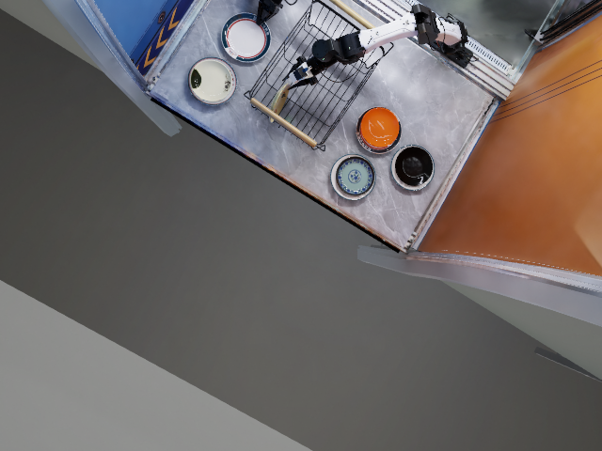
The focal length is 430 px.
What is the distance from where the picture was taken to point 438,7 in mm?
1708

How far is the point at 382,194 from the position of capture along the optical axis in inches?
65.97

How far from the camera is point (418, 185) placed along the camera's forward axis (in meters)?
1.683

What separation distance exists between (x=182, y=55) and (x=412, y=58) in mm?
881

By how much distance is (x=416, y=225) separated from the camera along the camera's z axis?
169.4 centimetres

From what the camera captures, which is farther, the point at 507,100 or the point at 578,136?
the point at 507,100

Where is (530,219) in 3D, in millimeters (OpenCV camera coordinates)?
(596, -16, 1122)

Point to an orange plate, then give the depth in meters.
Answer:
(385,129), 1.668 meters

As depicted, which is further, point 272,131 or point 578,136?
point 272,131

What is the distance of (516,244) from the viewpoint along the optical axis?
112.0 centimetres

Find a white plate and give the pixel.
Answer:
(332, 181)

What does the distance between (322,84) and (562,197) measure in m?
0.946

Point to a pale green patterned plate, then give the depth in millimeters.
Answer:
(348, 172), 1650 millimeters

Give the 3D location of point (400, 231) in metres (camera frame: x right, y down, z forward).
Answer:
(0.388, 0.024, 1.687)

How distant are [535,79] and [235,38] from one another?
3.707 ft

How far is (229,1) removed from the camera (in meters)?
1.608

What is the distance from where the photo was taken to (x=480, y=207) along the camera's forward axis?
56.24 inches

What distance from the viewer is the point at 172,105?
62.51 inches

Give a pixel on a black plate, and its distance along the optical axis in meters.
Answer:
[406,165], 1.679 meters

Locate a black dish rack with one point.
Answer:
[279,120]

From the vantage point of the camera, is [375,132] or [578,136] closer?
[578,136]

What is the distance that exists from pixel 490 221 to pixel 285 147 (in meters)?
0.765
